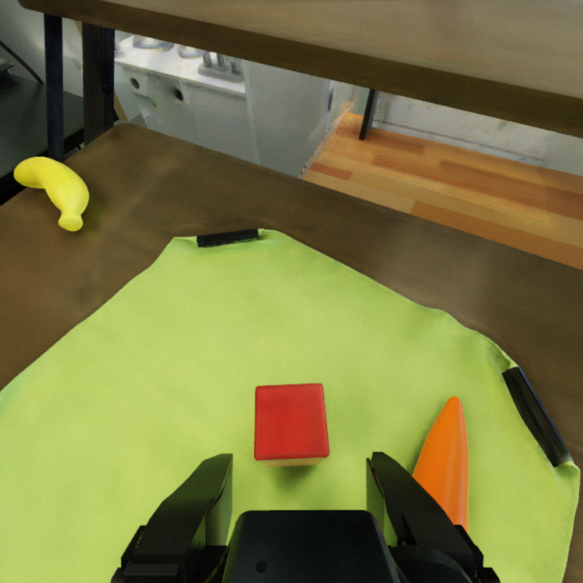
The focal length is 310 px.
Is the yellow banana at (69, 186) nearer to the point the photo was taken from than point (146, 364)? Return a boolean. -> false
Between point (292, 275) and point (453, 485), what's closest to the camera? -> point (453, 485)
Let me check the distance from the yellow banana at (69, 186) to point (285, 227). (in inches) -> approximately 7.1 inches
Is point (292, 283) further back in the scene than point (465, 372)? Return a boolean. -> true
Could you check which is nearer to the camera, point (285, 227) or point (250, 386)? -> point (250, 386)
